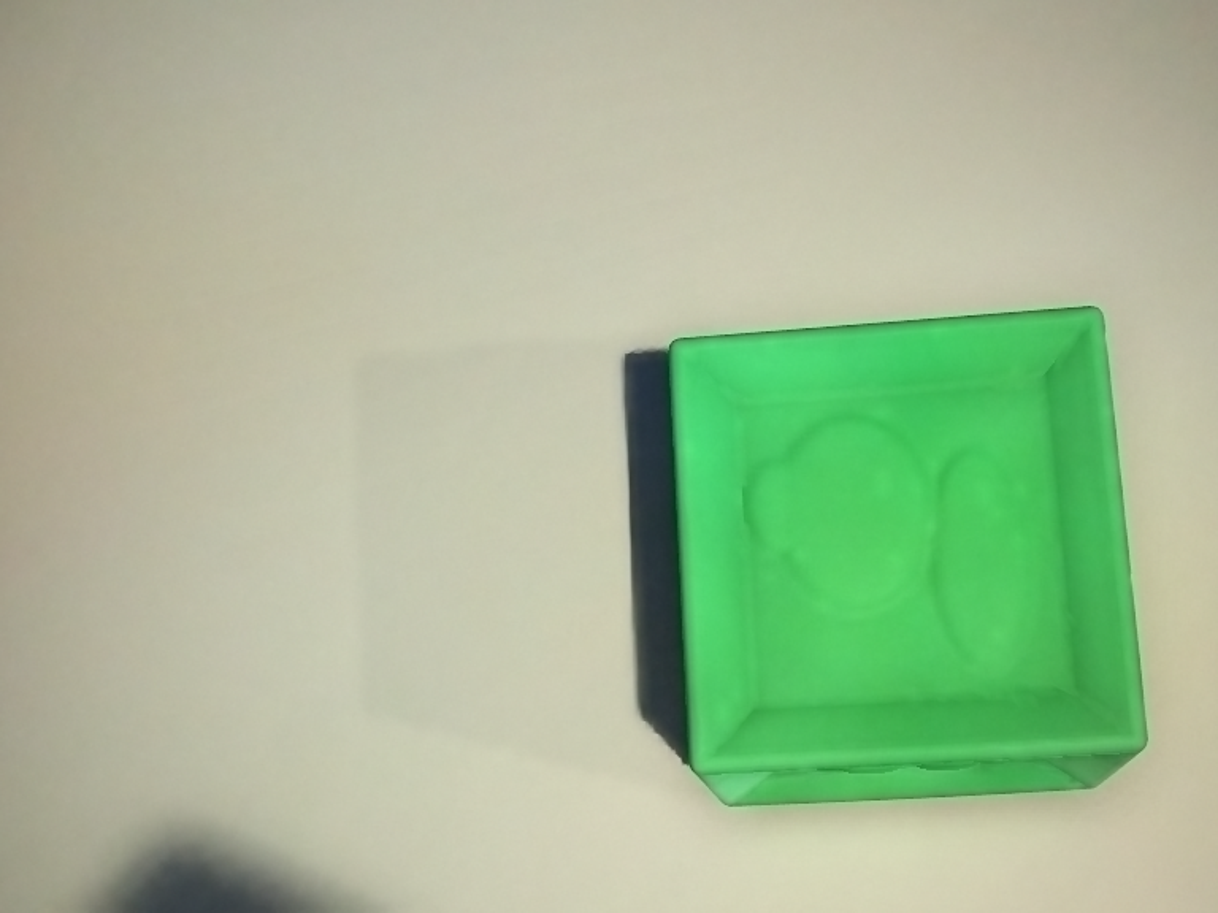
Query: is the green cube thinner than 0.025 m across
Options: Yes | No
Result: No
